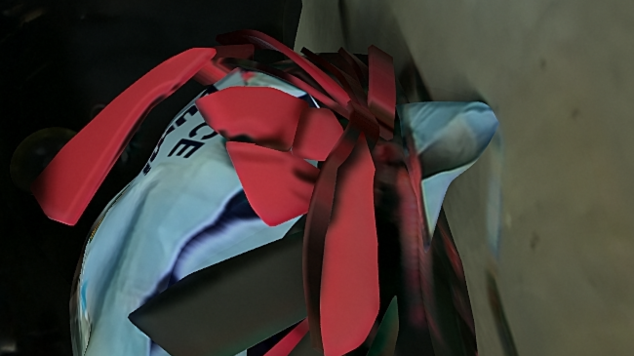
Estimate the camera's range to pixel (x=396, y=231). (in cm) Return JSON.
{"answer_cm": 43.5}
Measure how far pixel (x=157, y=111) and pixel (x=57, y=24) are from each other. (in cm) Return JSON.
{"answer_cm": 14.8}
Am I right that pixel (x=437, y=106) is closer to the camera than pixel (x=157, y=111), or not? Return JSON.
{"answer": true}
Taking 70 centimetres as the threshold, is pixel (x=57, y=24) beyond it from the camera? Return JSON.
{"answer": false}
Report the depth value at pixel (x=431, y=168). (in cm) Return JSON.
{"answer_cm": 44.5}
